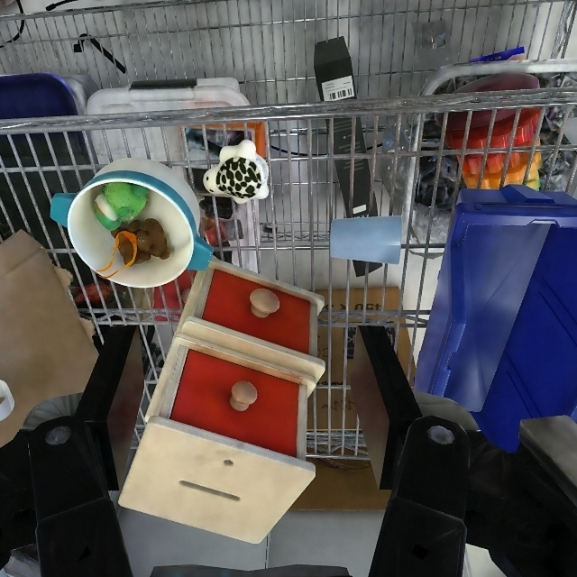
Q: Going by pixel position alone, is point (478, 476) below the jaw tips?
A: Yes.
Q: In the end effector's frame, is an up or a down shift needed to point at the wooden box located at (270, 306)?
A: Down.
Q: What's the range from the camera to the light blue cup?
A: 50.4 centimetres.
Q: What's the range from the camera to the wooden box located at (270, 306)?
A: 53.6 centimetres.
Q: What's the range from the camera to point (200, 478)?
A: 46.9 centimetres.
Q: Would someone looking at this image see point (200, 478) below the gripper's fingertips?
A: Yes.
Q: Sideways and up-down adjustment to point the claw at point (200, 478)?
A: 3.9 centimetres to the left and 28.8 centimetres down.
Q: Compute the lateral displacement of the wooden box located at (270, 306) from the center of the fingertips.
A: 2.7 centimetres to the right.
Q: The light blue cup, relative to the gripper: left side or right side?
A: Right.
